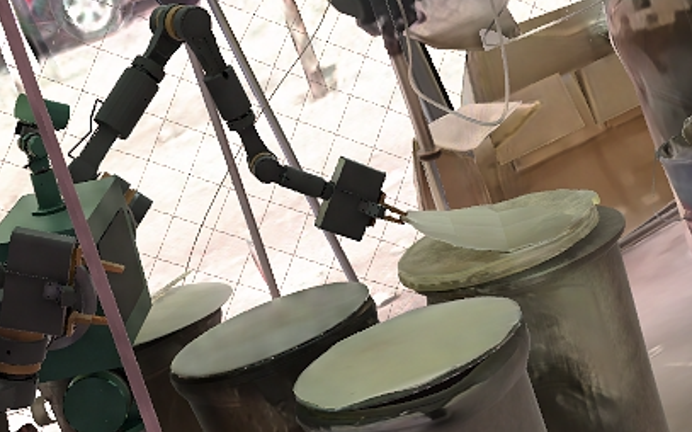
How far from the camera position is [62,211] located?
3446 millimetres

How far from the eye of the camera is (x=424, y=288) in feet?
12.977

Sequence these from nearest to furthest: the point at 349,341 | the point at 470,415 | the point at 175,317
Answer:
the point at 470,415 → the point at 349,341 → the point at 175,317

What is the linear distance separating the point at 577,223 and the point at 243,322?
670mm

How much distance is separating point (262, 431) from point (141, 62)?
0.716 m

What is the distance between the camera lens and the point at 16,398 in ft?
10.181

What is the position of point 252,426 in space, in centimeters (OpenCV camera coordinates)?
(-17.1, 38.4, 384.6)

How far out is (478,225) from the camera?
13.389ft

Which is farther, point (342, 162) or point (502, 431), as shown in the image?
point (342, 162)

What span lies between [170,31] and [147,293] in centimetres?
54.1

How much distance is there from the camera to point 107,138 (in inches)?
152.42

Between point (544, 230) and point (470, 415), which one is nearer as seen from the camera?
point (470, 415)

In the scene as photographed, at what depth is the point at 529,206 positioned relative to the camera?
4158 millimetres

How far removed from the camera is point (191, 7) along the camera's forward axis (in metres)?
3.869

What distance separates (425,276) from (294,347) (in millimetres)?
310

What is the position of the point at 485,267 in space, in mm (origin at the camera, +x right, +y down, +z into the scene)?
(258, 96, 3877)

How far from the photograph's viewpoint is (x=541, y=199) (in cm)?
417.0

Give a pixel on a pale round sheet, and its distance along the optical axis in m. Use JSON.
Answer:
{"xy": [475, 221], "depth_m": 4.110}

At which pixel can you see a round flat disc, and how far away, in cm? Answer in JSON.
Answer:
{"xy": [386, 397], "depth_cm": 336.8}
